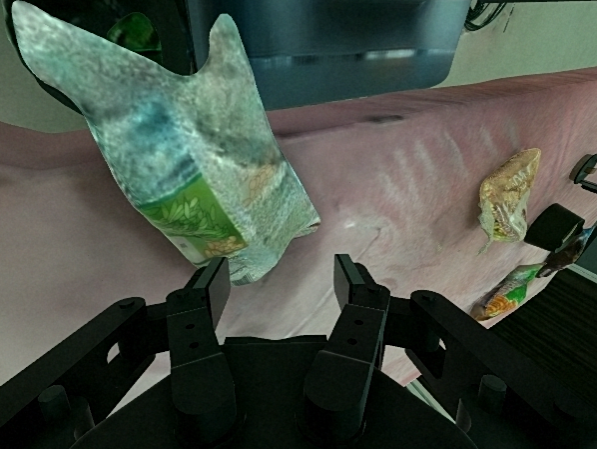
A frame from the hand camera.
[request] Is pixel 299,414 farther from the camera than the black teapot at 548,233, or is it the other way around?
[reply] The black teapot at 548,233.
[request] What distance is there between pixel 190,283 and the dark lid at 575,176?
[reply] About 73.0cm.
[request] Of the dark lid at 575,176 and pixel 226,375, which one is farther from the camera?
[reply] The dark lid at 575,176.
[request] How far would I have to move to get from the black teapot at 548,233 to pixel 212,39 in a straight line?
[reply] About 70.7cm.
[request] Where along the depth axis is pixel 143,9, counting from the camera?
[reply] About 68.7cm.
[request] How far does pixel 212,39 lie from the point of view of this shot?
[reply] About 14.4cm.
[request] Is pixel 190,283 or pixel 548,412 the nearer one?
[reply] Pixel 548,412.
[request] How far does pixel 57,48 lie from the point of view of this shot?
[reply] About 12.0cm.
